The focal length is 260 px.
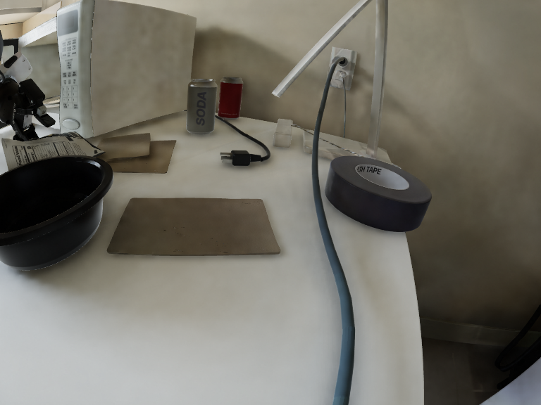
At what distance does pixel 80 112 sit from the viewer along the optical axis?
1.341 feet

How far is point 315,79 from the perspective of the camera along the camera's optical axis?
0.68m

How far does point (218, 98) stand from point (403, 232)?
2.280 ft

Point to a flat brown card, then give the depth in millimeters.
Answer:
[160, 149], 445 millimeters

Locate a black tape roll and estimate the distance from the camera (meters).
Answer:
(362, 190), 0.298 meters

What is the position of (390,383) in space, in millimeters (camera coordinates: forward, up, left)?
(134, -122, -81)

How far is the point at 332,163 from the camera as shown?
0.36 metres

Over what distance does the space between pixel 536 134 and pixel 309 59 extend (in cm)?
78.1

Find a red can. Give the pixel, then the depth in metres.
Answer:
(226, 91), 0.675 metres

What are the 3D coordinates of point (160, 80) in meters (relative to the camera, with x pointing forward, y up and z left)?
(0.586, 0.315, 0.284)

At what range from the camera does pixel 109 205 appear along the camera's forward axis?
27.3cm

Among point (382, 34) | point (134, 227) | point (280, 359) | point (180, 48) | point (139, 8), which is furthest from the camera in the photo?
point (180, 48)

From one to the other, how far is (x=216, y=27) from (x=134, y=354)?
845 mm

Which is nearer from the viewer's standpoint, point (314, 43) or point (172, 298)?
point (172, 298)

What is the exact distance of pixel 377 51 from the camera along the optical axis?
1.382 ft

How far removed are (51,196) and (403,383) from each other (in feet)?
1.36

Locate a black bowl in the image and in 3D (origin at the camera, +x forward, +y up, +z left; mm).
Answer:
[57, 190], at (260, 16, 274)

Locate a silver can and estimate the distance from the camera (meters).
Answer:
(199,104), 0.517 meters

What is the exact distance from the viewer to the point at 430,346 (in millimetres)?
907

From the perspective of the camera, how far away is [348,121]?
0.70 metres

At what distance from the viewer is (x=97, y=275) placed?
18.2 centimetres

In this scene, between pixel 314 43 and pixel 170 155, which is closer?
pixel 170 155
